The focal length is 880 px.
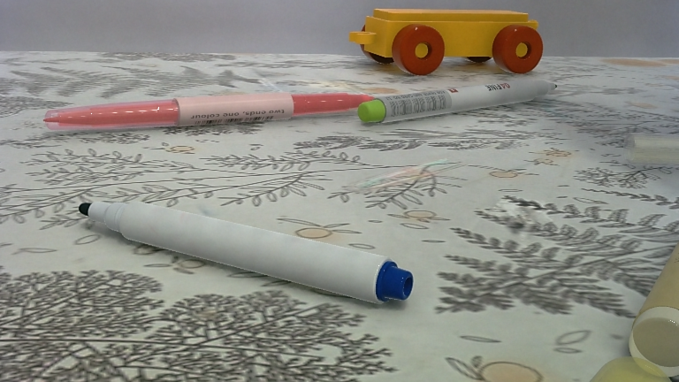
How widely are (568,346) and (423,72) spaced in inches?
13.25

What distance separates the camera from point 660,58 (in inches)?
24.31

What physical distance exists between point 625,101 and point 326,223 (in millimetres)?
258

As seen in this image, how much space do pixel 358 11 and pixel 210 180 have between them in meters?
0.367

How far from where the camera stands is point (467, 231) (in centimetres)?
22.5

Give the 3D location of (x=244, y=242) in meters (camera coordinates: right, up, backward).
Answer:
(-0.020, -0.011, -0.187)

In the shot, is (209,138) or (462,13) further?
(462,13)

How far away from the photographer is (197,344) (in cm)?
15.6

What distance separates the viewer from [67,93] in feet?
1.292

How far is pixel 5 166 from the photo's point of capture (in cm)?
26.8

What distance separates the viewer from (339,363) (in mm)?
151

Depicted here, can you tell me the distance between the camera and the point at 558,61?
57.9 cm

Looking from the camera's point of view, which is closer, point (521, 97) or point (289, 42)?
point (521, 97)

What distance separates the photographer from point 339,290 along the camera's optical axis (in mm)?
177

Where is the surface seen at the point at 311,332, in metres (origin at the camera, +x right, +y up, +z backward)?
(-0.005, -0.026, -0.163)

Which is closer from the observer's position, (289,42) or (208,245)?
(208,245)

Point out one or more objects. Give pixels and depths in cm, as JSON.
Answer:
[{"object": "yellow toy car", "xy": [489, 30], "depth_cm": 50.9}, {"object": "white pen", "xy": [432, 101], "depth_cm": 36.7}]

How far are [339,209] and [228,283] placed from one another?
0.061 m
